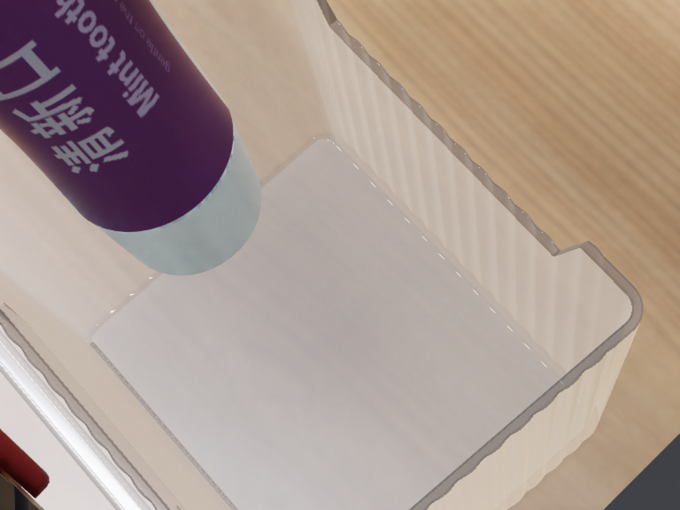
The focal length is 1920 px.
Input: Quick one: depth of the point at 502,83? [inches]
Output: 18.0 inches
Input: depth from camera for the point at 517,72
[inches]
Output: 18.0 inches
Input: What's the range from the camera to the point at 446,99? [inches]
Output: 18.0 inches
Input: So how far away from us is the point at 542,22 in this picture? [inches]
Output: 18.1 inches
